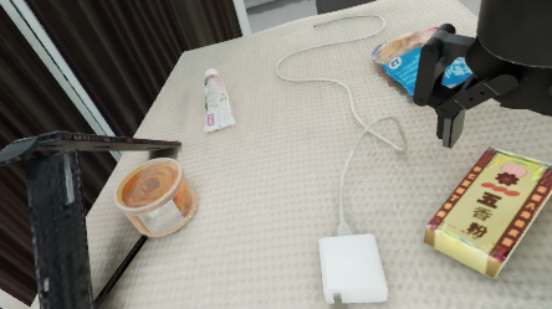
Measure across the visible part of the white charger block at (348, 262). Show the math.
Actual size ≈ 5.7 cm
Edge pixels: (342, 235), (358, 302)
Size in the image = √((358 − 342)² + (302 − 235)²) = 69 px
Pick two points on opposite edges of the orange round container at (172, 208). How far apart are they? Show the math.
Actual size ≈ 8.3 cm
Edge pixels: (138, 230), (196, 194)
Size in the image = √((196 − 138)² + (230 − 194)²) = 68 px
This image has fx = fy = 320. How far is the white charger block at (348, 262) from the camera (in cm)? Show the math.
Distance = focal length × actual size ÷ size in the image = 320 × 5.7 ÷ 69 = 26.4 cm
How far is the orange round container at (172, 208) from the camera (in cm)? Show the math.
Distance = focal length × actual size ÷ size in the image = 320 × 8.3 ÷ 68 = 39.1 cm
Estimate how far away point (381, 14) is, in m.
0.67
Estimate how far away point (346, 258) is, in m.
0.28
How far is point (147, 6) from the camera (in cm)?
99.0
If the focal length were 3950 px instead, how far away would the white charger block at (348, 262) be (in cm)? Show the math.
Distance = focal length × actual size ÷ size in the image = 3950 × 5.7 ÷ 69 = 326.3 cm
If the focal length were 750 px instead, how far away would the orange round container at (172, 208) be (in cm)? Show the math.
Distance = focal length × actual size ÷ size in the image = 750 × 8.3 ÷ 68 = 91.5 cm
